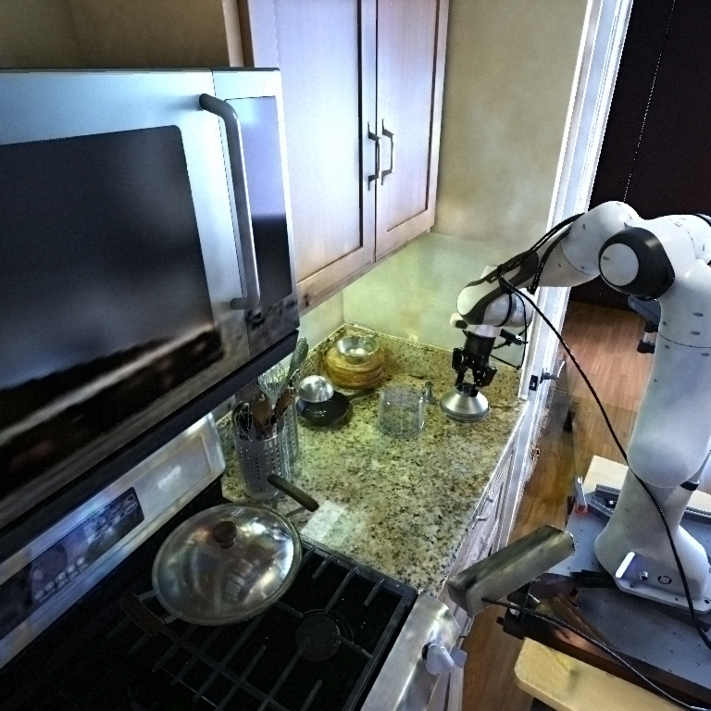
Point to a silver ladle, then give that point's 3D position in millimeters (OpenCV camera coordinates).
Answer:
(305, 389), at (-118, 81, 1208)

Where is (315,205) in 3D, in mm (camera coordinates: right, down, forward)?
(-73, -270, 912)

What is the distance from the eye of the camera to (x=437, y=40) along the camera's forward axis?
45.89 inches

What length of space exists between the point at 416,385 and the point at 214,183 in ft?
3.743

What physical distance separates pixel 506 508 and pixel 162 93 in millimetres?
1854

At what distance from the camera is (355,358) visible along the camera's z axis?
61.07 inches

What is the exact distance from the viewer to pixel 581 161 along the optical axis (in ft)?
4.269

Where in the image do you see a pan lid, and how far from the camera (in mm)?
(235, 568), 896 mm

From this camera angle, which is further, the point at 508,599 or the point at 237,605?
the point at 237,605

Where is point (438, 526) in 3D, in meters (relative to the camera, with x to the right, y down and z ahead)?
(0.186, 0.384, 1.136)

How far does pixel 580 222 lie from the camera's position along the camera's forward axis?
91.7 cm

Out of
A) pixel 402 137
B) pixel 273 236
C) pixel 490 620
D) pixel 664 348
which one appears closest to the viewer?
pixel 273 236

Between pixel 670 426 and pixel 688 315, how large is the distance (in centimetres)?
18.3

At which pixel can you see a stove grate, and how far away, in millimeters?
(408, 597), 961 millimeters

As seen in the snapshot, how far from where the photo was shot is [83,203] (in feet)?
1.489

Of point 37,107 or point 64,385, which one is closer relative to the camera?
point 37,107

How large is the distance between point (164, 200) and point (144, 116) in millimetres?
80

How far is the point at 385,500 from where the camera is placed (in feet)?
3.954

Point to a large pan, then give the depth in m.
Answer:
(283,488), 1.060 m

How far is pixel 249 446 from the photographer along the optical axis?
1125 millimetres

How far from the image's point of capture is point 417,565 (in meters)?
1.050

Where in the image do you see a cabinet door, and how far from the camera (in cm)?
[405, 31], 104.1 cm
